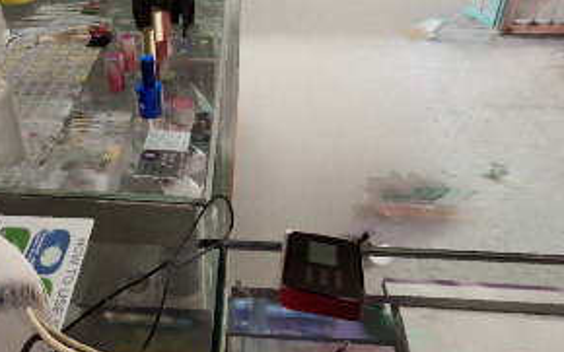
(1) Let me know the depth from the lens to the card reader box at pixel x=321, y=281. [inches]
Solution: 19.3 inches
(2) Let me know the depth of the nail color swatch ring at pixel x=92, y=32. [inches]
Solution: 34.1 inches
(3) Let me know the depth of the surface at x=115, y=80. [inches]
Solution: 28.6 inches
